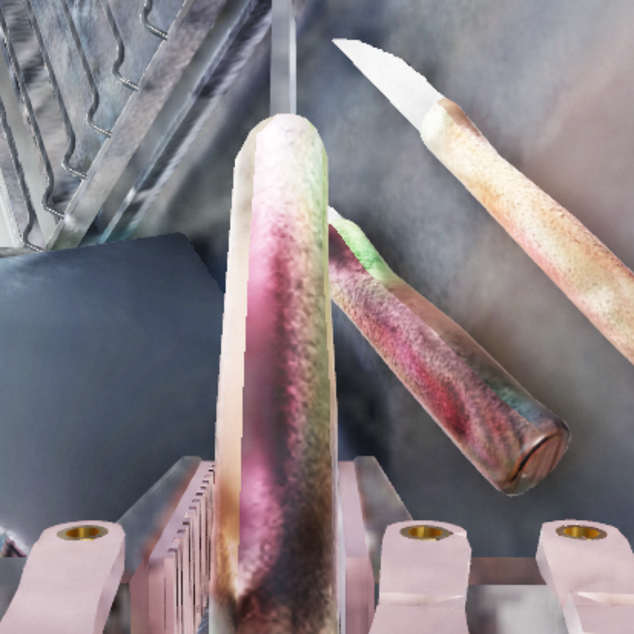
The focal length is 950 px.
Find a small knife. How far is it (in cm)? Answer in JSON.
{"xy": [278, 255], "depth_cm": 17.7}
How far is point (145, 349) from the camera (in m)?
0.34
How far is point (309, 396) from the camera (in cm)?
16.6
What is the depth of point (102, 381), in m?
0.32
